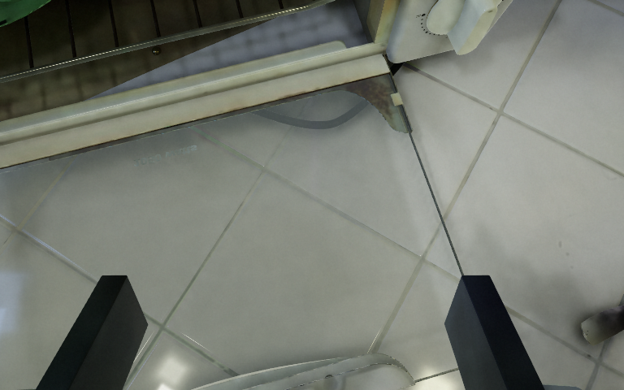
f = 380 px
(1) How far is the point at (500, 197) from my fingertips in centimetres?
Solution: 17 cm.
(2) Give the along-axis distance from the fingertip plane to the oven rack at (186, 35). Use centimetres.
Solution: 11 cm.
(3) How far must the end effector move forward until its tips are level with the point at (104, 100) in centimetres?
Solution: 12 cm.
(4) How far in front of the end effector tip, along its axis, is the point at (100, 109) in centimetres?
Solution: 12 cm.
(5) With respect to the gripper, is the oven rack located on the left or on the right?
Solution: Left.
